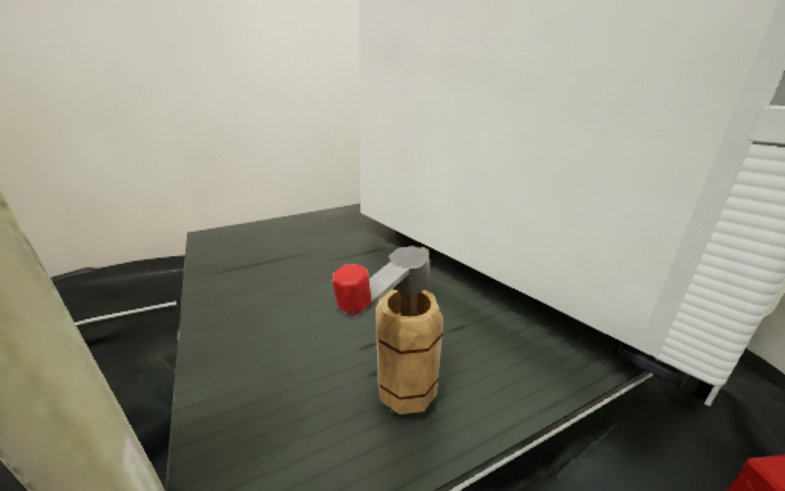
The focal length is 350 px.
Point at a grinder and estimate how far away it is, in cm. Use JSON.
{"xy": [414, 356], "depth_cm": 22.9}
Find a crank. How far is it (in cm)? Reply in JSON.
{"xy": [358, 286], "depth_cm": 16.8}
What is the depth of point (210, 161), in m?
0.85
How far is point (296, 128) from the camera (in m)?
0.92
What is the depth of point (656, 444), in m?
0.42
